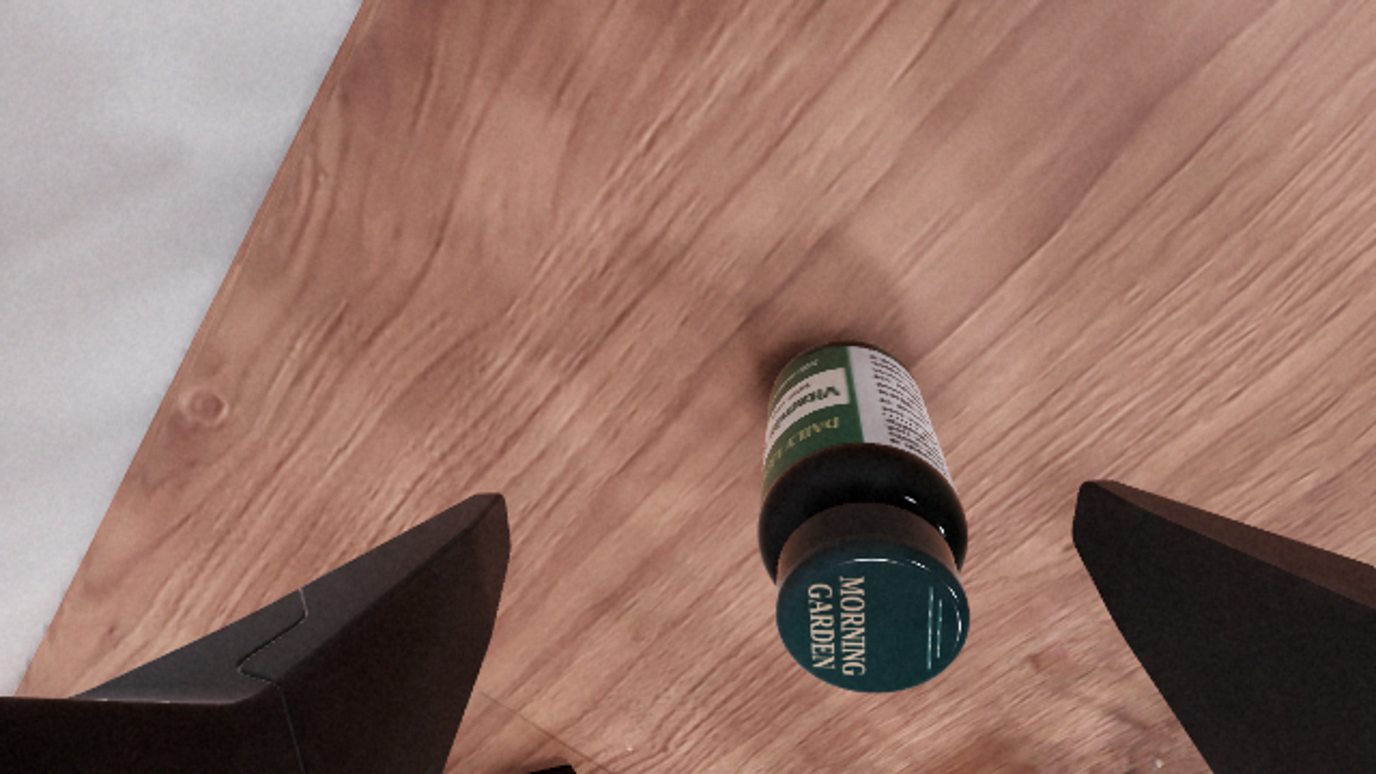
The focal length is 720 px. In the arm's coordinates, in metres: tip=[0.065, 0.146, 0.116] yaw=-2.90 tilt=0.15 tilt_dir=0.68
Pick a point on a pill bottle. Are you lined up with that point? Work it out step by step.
Pill bottle: pixel (846, 572)
Spot straight below the gripper: (794, 285)
Error right in the image ≈ 0.011 m
Error up in the image ≈ -0.027 m
Image right, in the arm's axes = (cos(yaw), sin(yaw)) = (cos(-2.90), sin(-2.90)) = (-0.971, -0.239)
Image up, in the arm's axes = (-sin(yaw), cos(yaw)) = (0.239, -0.971)
Move = error right * image right + error up * image up = 0.011 * (-0.971, -0.239) + (-0.027) * (0.239, -0.971) = (-0.017, 0.024) m
Goal = tip + move = (0.065, 0.146) + (-0.017, 0.024) = (0.048, 0.170) m
Distance to move = sqrt((-0.017)^2 + 0.024^2) = 0.029 m
Lined up (within 0.02 m)? 0.029 >= 0.02, so no
